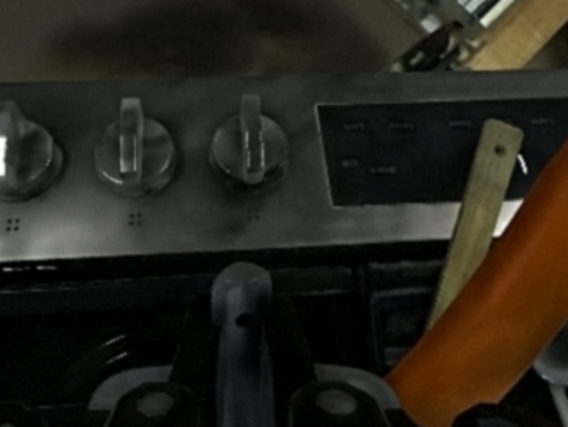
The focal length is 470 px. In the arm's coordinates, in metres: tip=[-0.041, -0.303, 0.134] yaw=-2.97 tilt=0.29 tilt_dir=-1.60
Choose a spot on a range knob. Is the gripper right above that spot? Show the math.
Range knob: pixel (11, 174)
Spot straight below the gripper: (216, 278)
Offset right in the picture ≈ -0.125 m
Offset up in the picture ≈ 0.062 m
Picture right, in the arm's axes = (cos(yaw), sin(yaw)) = (cos(-2.97), sin(-2.97)) = (-0.985, -0.171)
Picture up, in the arm's axes = (-sin(yaw), cos(yaw)) = (0.171, -0.985)
Move = offset right × picture right + offset up × picture up = -0.125 × (-0.985, -0.171) + 0.062 × (0.171, -0.985) = (0.134, -0.040) m
Goal = tip + move = (-0.041, -0.303) + (0.134, -0.040) = (0.093, -0.343) m
Distance to move = √(0.134² + (-0.040)²) = 0.140 m
Lined up (within 0.02 m)? 0.140 ≥ 0.02, so no
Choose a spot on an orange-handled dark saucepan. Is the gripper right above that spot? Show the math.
Orange-handled dark saucepan: pixel (508, 295)
Spot straight below the gripper: (216, 278)
Offset right in the picture ≈ 0.086 m
Offset up in the picture ≈ 0.005 m (measured parallel to the ground, though from here the point appears below the landing spot)
Picture right, in the arm's axes = (cos(yaw), sin(yaw)) = (cos(-2.97), sin(-2.97)) = (-0.985, -0.171)
Picture up, in the arm's axes = (-sin(yaw), cos(yaw)) = (0.171, -0.985)
Move = offset right × picture right + offset up × picture up = 0.086 × (-0.985, -0.171) + 0.005 × (0.171, -0.985) = (-0.084, -0.020) m
Goal = tip + move = (-0.041, -0.303) + (-0.084, -0.020) = (-0.125, -0.323) m
Distance to move = √((-0.084)² + (-0.020)²) = 0.086 m
Lined up (within 0.02 m)? 0.086 ≥ 0.02, so no
